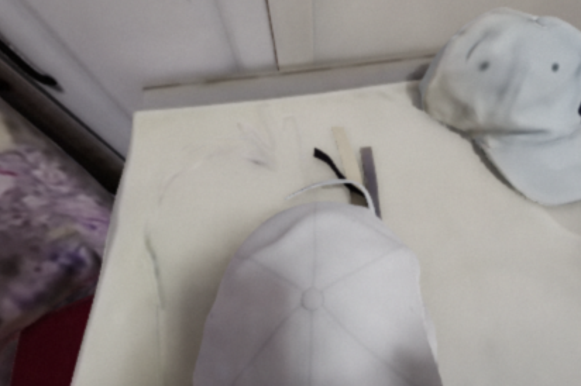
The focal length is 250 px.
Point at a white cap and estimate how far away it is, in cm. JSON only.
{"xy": [301, 292], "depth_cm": 11.7}
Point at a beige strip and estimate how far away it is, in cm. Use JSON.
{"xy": [350, 162], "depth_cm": 34.2}
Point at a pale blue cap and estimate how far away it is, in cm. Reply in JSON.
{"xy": [504, 59], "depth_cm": 27.6}
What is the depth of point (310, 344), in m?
0.112
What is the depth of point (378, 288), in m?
0.129
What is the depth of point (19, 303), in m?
0.417
